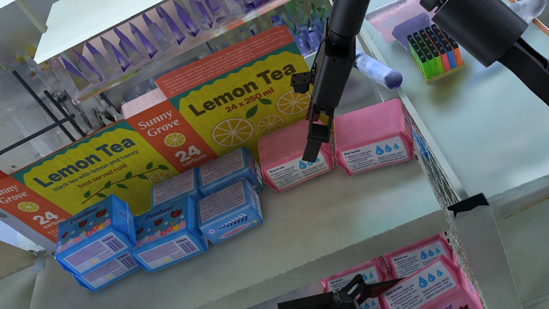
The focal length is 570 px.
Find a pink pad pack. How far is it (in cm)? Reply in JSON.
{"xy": [392, 143], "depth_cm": 103.9}
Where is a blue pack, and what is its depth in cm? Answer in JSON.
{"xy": [234, 201], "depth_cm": 110.5}
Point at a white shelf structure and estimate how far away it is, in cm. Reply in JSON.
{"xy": [475, 234], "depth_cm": 89.1}
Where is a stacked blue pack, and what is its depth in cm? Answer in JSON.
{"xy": [114, 230], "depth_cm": 108.0}
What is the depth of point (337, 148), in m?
1.06
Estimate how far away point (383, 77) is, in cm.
110.0
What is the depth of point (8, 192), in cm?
116.4
